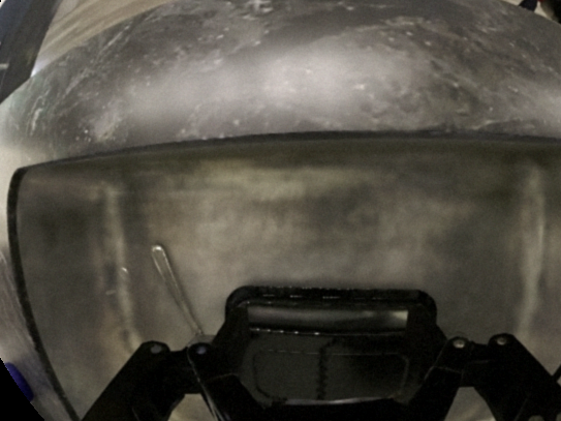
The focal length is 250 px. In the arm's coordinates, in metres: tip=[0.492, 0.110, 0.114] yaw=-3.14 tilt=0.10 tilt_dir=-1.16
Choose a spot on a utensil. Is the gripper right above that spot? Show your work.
Utensil: pixel (169, 279)
Going straight down, the gripper lands at: (327, 269)
Gap right in the picture ≈ -0.169 m
Gap up in the picture ≈ -0.024 m
Picture right, in the arm's axes = (cos(yaw), sin(yaw)) = (cos(-3.14), sin(-3.14)) = (-1.000, -0.002)
Picture up, in the arm's axes = (-sin(yaw), cos(yaw)) = (0.002, -1.000)
Move = gap right × picture right + gap up × picture up = -0.169 × (-1.000, -0.002) + (-0.024) × (0.002, -1.000) = (0.169, 0.024) m
Target = tip + move = (0.492, 0.110) + (0.169, 0.024) = (0.661, 0.134) m
Distance to move = √(0.169² + 0.024²) = 0.171 m
Lined up (within 0.02 m)? 0.171 ≥ 0.02, so no
